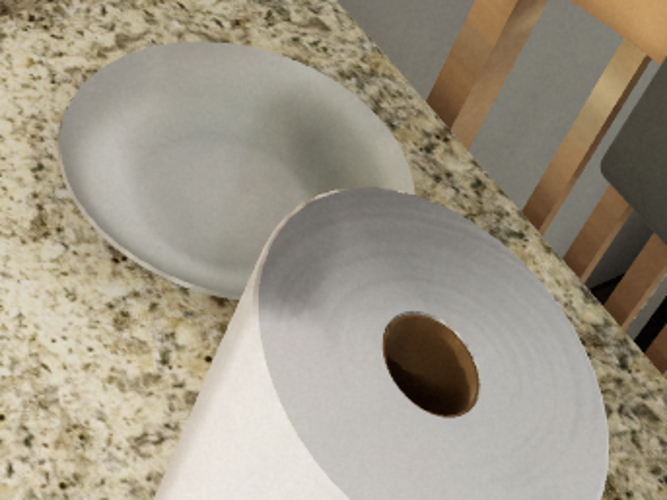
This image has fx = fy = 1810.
* **distant one of the white paper towel roll near (362, 399), pixel (86, 55):** pixel (86, 55)
* **camera-to-pixel (255, 446) distance (centimetres):** 70.6
* **pixel (658, 261) depth from viewpoint (centimetres):** 135.5
* **3D distance between pixel (255, 446) and the white paper towel roll near (362, 399) (centimetres):** 4.6
* **which farther pixel (496, 69) or pixel (245, 181):** pixel (496, 69)
* **pixel (372, 150) depth (from camera) (centimetres):** 116.0
* **viewer distance to pixel (421, 119) (centimetres):** 123.8
